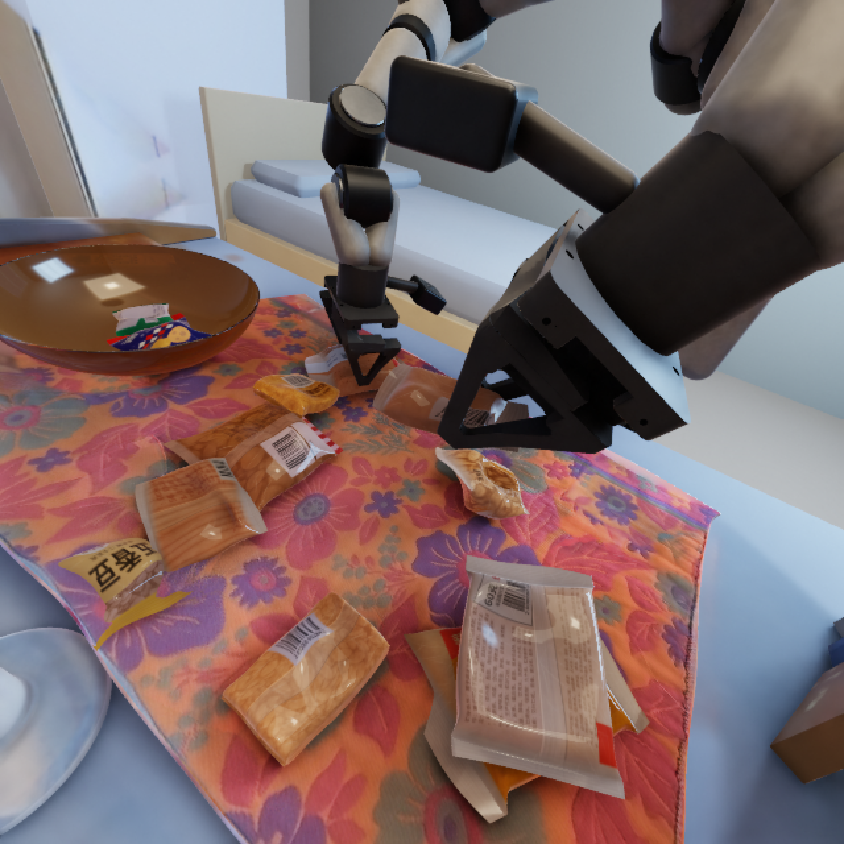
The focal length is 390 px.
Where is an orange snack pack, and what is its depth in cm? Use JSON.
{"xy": [326, 682], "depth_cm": 24.7}
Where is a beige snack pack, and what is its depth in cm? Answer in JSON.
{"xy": [542, 670], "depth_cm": 26.0}
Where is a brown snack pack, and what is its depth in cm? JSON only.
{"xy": [182, 508], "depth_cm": 32.6}
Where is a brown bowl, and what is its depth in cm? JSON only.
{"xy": [53, 293], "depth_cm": 49.7}
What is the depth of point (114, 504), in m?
0.335
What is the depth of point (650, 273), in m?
0.119
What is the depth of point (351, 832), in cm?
21.5
